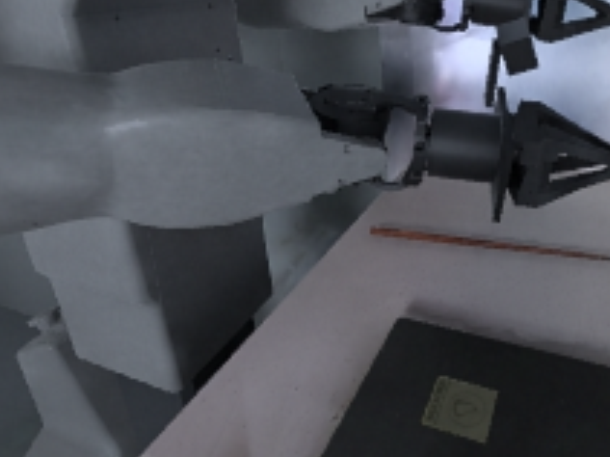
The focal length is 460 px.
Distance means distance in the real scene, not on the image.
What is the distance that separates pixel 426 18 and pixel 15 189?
377mm

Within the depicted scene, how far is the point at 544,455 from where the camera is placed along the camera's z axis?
0.294m

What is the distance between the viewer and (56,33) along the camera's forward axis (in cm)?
37.8

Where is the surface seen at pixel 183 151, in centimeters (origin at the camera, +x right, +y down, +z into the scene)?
(-6.3, -5.6, 29.8)

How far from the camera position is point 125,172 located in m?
0.302

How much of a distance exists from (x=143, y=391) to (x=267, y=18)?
1.575 feet

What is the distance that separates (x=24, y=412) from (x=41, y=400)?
2.858 ft

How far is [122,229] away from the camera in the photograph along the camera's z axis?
468 mm

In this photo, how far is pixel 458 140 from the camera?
318mm

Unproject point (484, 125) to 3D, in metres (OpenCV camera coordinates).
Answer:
(0.142, -0.082, 0.314)

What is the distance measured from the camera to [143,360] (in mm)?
581

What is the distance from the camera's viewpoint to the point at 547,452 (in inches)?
11.61

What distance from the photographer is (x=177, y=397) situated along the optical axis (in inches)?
24.94

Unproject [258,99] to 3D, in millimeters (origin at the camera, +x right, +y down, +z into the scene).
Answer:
(-22, -93, 308)

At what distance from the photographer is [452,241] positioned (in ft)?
1.619
